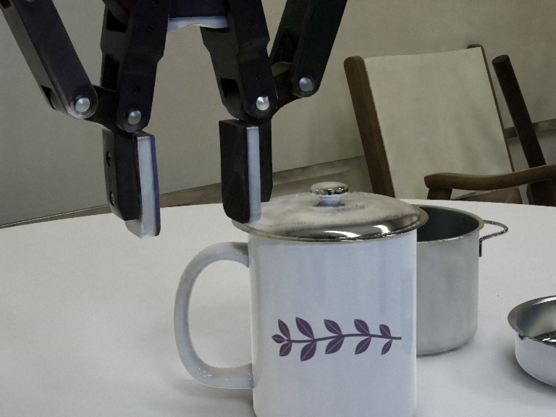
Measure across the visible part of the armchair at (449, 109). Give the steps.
True span: about 29.3 cm
Edges: (443, 52), (458, 196)
Span in the image = sqrt((458 - 443)^2 + (196 - 52)^2) = 145 px
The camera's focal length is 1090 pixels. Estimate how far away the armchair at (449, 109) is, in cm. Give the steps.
Distance = focal length * true span / span in the image = 1090 * 29.3 / 145 = 220.3 cm
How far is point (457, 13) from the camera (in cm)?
228.3
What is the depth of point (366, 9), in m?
2.112
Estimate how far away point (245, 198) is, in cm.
39.9
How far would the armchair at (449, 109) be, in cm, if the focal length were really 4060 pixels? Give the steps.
Distance = focal length * true span / span in the image = 4060 * 29.3 / 145 = 820.4 cm
